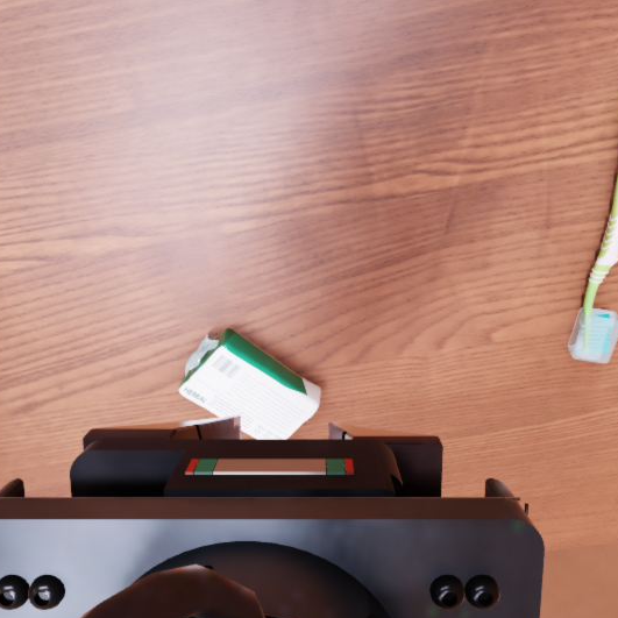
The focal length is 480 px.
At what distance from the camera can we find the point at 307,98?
0.265 metres

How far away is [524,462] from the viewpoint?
1.334 ft

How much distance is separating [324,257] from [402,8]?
0.490 feet

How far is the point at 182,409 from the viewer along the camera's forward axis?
38.2cm

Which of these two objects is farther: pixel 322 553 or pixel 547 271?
pixel 547 271

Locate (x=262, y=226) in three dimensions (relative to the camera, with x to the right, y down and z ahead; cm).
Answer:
(-3.0, -5.4, 30.4)

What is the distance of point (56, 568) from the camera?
8.7 centimetres

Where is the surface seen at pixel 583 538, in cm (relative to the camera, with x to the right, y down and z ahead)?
(25.5, 21.1, 45.5)

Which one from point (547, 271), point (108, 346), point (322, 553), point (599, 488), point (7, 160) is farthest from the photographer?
point (599, 488)

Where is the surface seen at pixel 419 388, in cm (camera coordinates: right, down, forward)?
(8.5, 5.9, 36.9)

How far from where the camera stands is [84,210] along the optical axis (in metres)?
0.301

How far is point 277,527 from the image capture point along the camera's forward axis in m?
0.084

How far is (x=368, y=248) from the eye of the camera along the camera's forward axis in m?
0.311

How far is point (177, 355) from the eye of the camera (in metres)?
0.356

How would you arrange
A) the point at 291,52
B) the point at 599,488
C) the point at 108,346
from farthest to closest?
the point at 599,488, the point at 108,346, the point at 291,52

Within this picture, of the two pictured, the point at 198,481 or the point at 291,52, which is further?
the point at 291,52

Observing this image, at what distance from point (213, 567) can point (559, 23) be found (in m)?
0.294

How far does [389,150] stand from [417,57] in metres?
0.052

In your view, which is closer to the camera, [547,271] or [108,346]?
[547,271]

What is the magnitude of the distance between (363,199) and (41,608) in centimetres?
25.3

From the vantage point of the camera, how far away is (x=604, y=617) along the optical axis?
0.413 meters

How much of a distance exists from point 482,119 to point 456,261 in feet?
0.297

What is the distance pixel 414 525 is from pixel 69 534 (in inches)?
2.31
